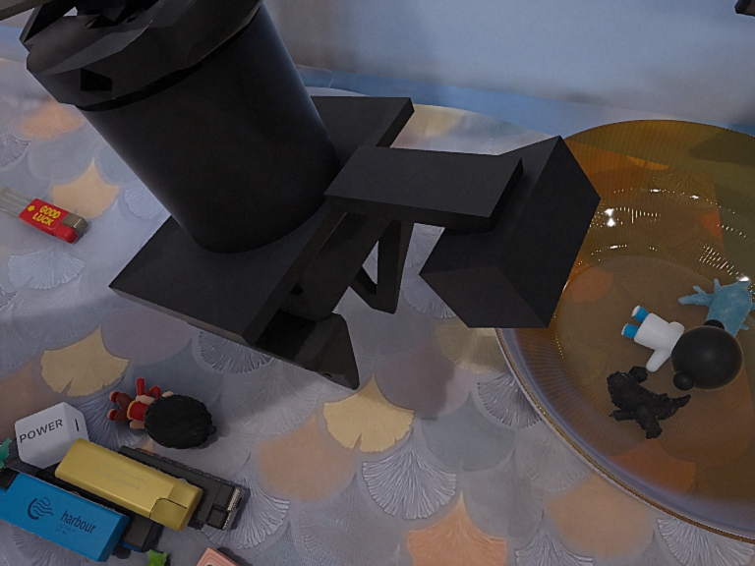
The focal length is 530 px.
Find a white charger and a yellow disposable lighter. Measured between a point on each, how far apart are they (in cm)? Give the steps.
White charger: at (63, 422), depth: about 30.8 cm
Yellow disposable lighter: at (151, 500), depth: about 29.1 cm
Difference across the image: about 7.0 cm
Depth difference = 30.8 - 29.1 = 1.7 cm
Distance = sqrt(difference across the image^2 + depth difference^2) = sqrt(7.0^2 + 1.7^2) = 7.2 cm
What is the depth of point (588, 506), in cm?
31.3
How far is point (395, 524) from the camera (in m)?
0.309
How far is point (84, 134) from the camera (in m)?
0.449
